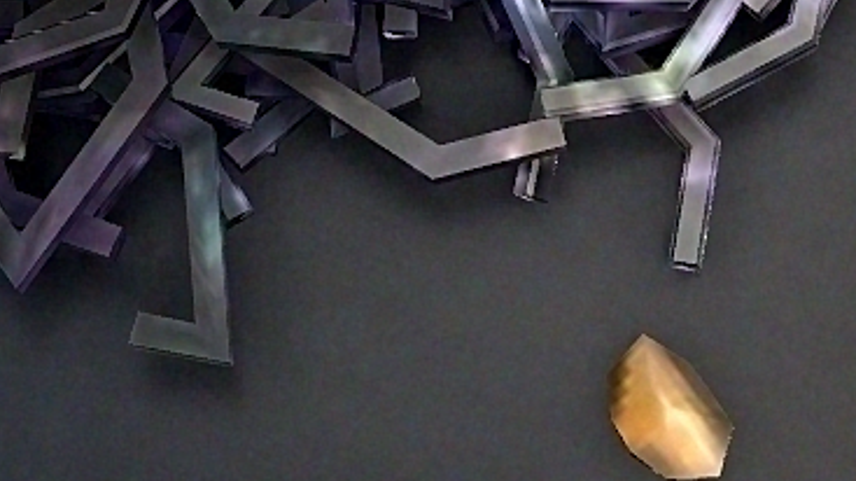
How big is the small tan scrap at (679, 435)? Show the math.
True size ≈ 1.5 cm
Endpoints: (621, 357), (712, 478)
Size in the image = √((712 - 621)² + (478 - 357)²) = 151 px
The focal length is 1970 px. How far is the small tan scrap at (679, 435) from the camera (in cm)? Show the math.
Depth = focal length × true size / size in the image = 1970 × 1.5 / 151 = 19.6 cm
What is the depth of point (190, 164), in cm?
20.6
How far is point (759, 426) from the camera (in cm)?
20.1
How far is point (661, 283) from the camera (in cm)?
20.8
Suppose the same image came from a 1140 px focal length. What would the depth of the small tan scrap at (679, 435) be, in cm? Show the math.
Depth = focal length × true size / size in the image = 1140 × 1.5 / 151 = 11.3 cm
